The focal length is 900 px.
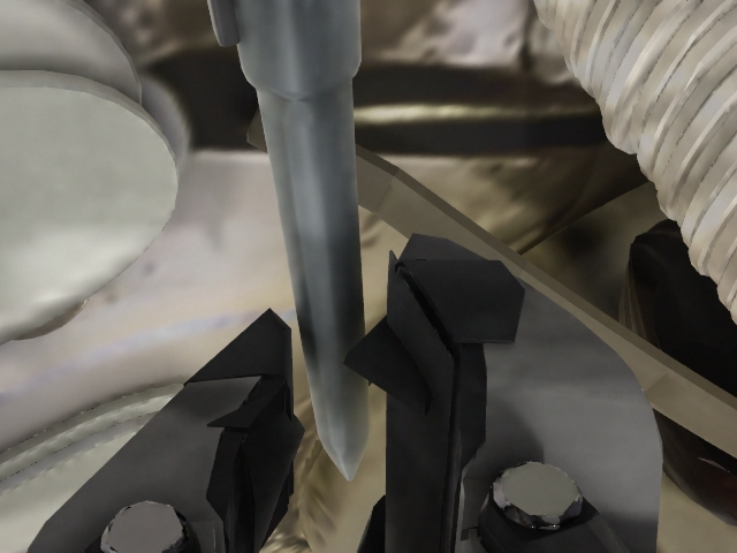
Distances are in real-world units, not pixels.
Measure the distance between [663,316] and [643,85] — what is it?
0.202ft

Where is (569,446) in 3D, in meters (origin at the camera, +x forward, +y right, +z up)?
(0.087, 0.019, -0.016)

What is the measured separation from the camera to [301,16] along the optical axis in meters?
0.07

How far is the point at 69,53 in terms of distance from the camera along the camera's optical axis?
15.6cm

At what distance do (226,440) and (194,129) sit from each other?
0.10m

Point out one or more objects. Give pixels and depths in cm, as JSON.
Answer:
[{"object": "grey pen", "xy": [313, 123], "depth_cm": 8.7}]

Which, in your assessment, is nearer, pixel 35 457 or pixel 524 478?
pixel 524 478

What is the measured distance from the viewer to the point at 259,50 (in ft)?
0.26

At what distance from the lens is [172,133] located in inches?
7.43

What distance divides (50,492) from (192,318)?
0.07 m

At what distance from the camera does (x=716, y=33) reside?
0.17 meters

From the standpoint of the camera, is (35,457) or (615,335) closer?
(615,335)

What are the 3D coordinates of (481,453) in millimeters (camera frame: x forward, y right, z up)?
(87, 11, -17)

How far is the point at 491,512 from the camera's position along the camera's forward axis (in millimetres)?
80

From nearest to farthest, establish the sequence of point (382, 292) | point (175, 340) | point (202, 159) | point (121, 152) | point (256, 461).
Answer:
point (256, 461) → point (121, 152) → point (202, 159) → point (175, 340) → point (382, 292)

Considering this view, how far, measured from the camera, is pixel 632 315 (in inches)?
9.43

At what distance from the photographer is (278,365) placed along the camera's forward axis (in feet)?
0.37

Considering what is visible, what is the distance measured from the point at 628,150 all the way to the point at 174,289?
0.12m
